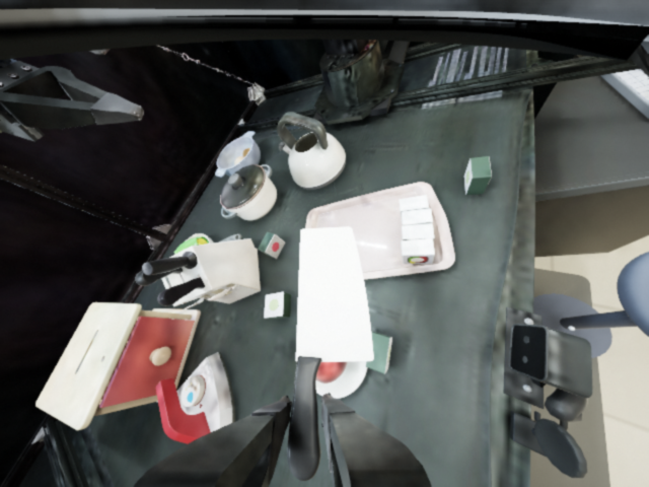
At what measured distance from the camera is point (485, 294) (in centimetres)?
22.5

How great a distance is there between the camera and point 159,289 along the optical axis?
18.37 inches

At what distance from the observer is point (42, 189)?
0.349 metres

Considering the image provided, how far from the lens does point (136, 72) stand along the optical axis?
44.1 cm

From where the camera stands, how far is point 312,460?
9.7 centimetres

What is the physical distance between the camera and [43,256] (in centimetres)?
37.2

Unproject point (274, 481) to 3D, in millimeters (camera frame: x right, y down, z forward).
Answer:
(-60, 285, 227)

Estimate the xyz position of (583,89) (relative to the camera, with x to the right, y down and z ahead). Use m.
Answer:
(0.731, -0.434, 0.535)

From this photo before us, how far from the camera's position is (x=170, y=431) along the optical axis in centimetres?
22.8

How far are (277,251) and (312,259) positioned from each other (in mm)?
222

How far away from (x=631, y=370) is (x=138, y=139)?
1592 mm

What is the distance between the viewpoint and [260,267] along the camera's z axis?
375mm

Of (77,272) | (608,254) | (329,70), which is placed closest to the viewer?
(329,70)

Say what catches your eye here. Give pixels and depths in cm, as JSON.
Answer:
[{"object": "white wedge-shaped appliance", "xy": [197, 405], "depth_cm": 27.7}, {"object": "knife", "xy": [333, 327], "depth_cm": 13.2}, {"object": "dark grey pot lid", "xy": [236, 184], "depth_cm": 38.6}, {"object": "small white block", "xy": [428, 231], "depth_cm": 24.2}, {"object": "toy box", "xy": [131, 352], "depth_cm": 27.7}]

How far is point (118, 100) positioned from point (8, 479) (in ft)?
2.471

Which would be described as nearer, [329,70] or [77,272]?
[329,70]

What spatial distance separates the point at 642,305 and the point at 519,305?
0.421 metres

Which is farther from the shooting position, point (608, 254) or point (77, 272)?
point (608, 254)
